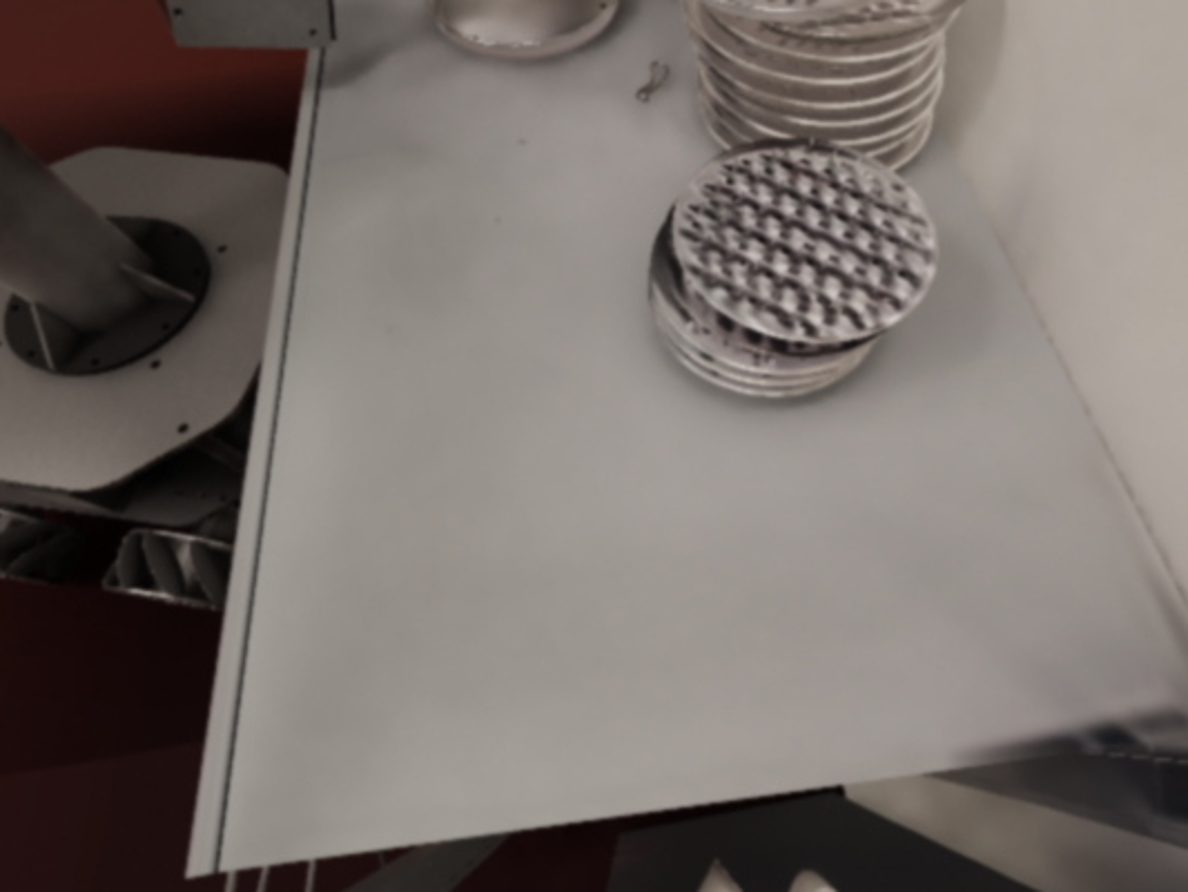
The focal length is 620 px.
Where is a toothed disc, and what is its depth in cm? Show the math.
Position in the image: (821, 241)
Endpoints: (673, 240), (936, 240)
Span in pixels = 936 - 673 = 263 px
Real span ≈ 11.9 cm
Distance = focal length * real span / span in pixels = 620 * 11.9 / 263 = 28.1 cm
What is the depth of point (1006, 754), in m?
0.246
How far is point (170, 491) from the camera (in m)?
0.869
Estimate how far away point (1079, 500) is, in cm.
29.3
